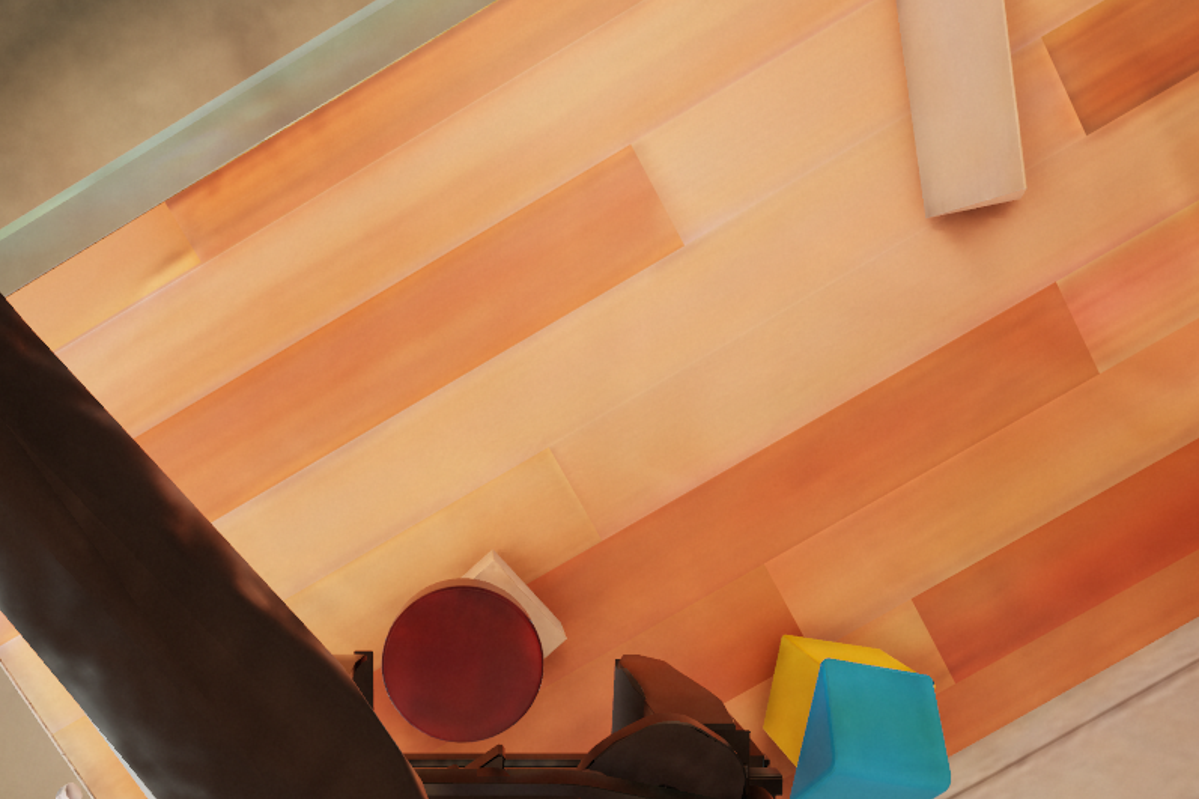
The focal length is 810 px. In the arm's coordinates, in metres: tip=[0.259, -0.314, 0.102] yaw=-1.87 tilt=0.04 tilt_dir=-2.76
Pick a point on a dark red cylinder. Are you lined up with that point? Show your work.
Dark red cylinder: at (468, 676)
Going straight down, the gripper lands at: (492, 682)
Gap right in the image: about -0.006 m
Gap up in the image: about 0.001 m
Image right, in the arm's axes = (cos(yaw), sin(yaw)) = (cos(-1.87), sin(-1.87)) = (-0.295, -0.956)
Image up, in the arm's axes = (-sin(yaw), cos(yaw)) = (0.956, -0.295)
Move = gap right * image right + gap up * image up = -0.006 * (-0.295, -0.956) + 0.001 * (0.956, -0.295) = (0.003, 0.005) m
Goal = tip + move = (0.259, -0.314) + (0.003, 0.005) = (0.262, -0.309) m
Length of the move = sqrt(0.003^2 + 0.005^2) = 0.006 m
Lined up (within 0.02 m)? 0.006 < 0.02, so yes
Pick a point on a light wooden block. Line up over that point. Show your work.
Light wooden block: at (965, 142)
Going straight down, the gripper lands at: (492, 682)
Gap right in the image: about 0.122 m
Gap up in the image: about 0.134 m
Image right, in the arm's axes = (cos(yaw), sin(yaw)) = (cos(-1.87), sin(-1.87)) = (-0.295, -0.956)
Image up, in the arm's axes = (-sin(yaw), cos(yaw)) = (0.956, -0.295)
Move = gap right * image right + gap up * image up = 0.122 * (-0.295, -0.956) + 0.134 * (0.956, -0.295) = (0.092, -0.156) m
Goal = tip + move = (0.259, -0.314) + (0.092, -0.156) = (0.351, -0.470) m
Length of the move = sqrt(0.092^2 + (-0.156)^2) = 0.181 m
Lined up before the move (within 0.02 m)? 0.181 >= 0.02, so no
